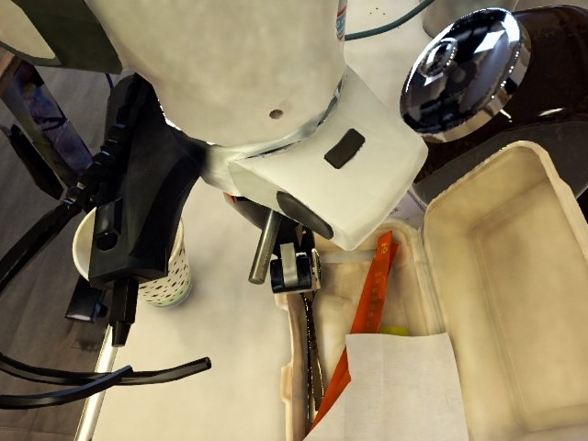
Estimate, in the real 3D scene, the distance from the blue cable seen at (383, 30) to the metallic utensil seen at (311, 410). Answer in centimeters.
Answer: 47.2
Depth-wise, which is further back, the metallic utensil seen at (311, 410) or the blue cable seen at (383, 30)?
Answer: blue cable
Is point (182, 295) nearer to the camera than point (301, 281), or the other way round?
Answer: point (301, 281)
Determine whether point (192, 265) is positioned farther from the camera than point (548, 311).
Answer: yes
